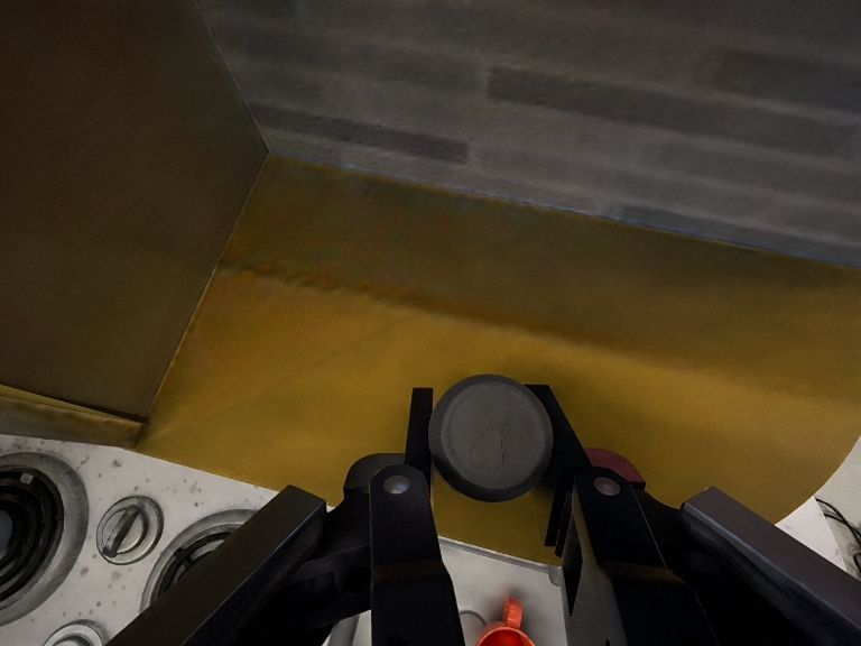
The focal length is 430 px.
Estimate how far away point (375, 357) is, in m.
0.163
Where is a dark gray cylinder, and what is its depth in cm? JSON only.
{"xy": [485, 413], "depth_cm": 9.3}
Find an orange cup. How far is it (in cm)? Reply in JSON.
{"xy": [511, 611], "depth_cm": 37.0}
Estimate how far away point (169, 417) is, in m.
0.156
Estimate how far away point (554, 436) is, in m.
0.098
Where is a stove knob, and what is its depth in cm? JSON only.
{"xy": [120, 533], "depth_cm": 35.0}
